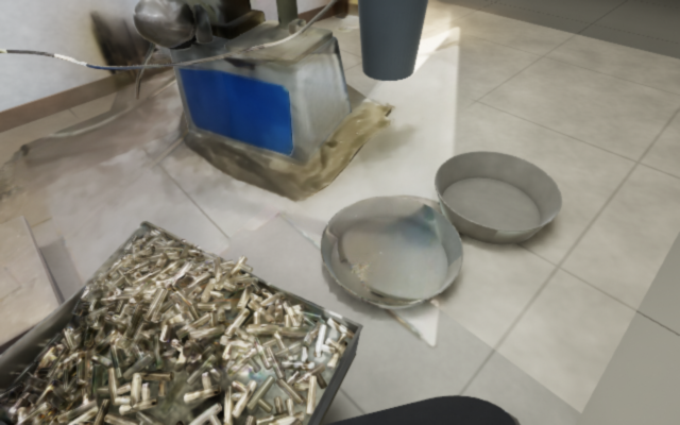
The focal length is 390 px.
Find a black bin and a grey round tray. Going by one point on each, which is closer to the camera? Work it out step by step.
Black bin: at (14, 367), depth: about 59.3 cm
Grey round tray: at (410, 254), depth: about 101.6 cm
Comparison: 59.3 < 101.6
Closer: black bin
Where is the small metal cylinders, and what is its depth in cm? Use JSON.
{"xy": [245, 358], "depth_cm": 53.5}
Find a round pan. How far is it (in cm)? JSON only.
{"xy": [503, 204], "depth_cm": 114.2}
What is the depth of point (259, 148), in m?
1.29
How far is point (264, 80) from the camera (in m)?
1.12
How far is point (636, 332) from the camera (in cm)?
84.9
